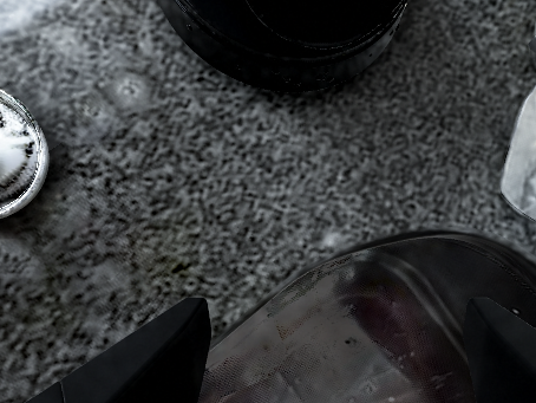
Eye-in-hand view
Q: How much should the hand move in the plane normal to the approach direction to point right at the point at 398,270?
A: Move the gripper 4.3 cm right and 10.7 cm down.
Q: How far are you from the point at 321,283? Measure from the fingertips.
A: Looks like 23.9 cm.
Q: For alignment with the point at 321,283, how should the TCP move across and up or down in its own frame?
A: Aligning the claw with the point at 321,283 in the tool frame takes 1.1 cm left and 11.7 cm down.
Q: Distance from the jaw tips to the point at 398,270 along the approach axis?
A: Something like 20.9 cm.
